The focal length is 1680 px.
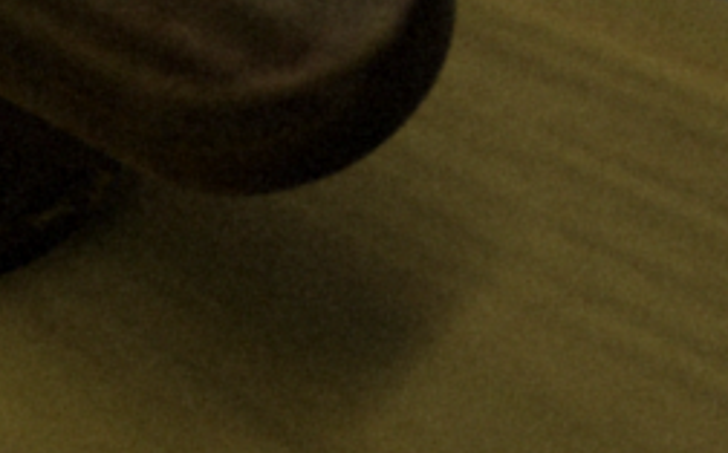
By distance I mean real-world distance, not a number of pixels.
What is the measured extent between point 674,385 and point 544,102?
0.220 ft

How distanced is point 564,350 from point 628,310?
1.3cm

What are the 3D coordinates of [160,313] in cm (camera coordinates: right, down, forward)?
(-3.1, 1.3, 25.9)

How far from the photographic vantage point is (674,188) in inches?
11.00

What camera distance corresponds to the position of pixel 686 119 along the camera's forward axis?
29.2 cm

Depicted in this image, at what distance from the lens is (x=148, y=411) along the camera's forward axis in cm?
24.5

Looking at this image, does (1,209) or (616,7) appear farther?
(616,7)

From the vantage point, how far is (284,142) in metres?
0.195

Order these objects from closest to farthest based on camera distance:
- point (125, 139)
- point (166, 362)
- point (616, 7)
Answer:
point (125, 139) < point (166, 362) < point (616, 7)

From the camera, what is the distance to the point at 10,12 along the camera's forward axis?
0.690 ft

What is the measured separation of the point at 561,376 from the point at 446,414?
0.74 inches

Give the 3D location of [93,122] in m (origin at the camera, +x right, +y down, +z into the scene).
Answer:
(-0.033, -0.013, 0.203)

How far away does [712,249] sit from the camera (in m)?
0.269

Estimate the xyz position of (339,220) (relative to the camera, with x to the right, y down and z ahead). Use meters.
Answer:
(-0.004, -0.001, 0.274)

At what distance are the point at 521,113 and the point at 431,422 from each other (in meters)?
0.072

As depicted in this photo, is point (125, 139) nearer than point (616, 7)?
Yes

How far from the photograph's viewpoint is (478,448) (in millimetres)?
240

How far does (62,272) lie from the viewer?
0.265 m

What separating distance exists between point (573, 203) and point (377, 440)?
2.34 inches

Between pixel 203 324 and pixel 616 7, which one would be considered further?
pixel 616 7

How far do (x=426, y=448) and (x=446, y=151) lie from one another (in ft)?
0.212

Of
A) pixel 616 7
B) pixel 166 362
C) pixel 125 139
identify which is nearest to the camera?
pixel 125 139

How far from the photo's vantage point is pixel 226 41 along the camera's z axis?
0.201m
